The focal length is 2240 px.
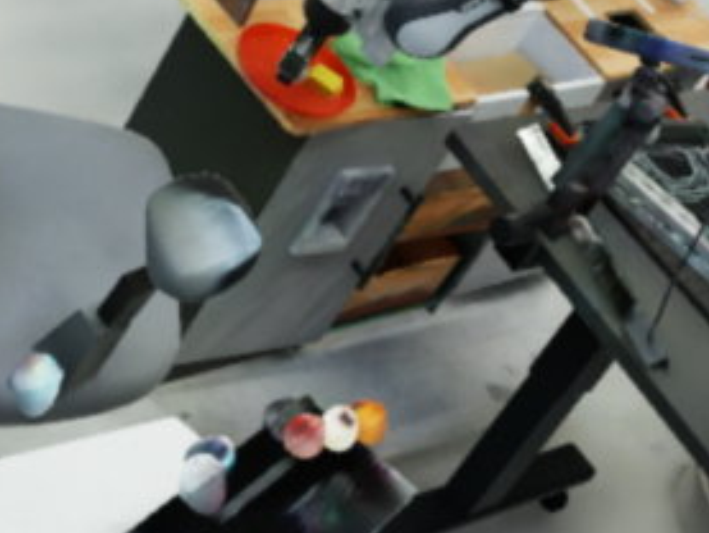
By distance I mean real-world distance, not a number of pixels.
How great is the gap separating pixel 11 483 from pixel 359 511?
1.191ft

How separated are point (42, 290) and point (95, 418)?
678 millimetres

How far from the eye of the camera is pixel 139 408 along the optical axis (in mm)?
3373

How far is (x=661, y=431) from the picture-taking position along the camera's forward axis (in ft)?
13.05

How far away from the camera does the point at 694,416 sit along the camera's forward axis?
2.75 metres

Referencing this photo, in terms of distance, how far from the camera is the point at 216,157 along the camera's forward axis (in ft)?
10.54

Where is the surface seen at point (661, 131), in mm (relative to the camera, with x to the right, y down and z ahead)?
(422, -184, 3083)

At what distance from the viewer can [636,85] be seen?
277.2cm

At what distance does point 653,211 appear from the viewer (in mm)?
2971

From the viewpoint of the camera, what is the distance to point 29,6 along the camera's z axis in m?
3.98

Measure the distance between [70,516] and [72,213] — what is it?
2.664 ft

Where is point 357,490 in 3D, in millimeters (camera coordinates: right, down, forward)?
(3, 223, 2227)

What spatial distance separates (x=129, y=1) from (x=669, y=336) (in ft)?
5.37

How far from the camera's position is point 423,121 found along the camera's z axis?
3.24m

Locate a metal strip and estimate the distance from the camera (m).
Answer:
(620, 293), 2.837 m
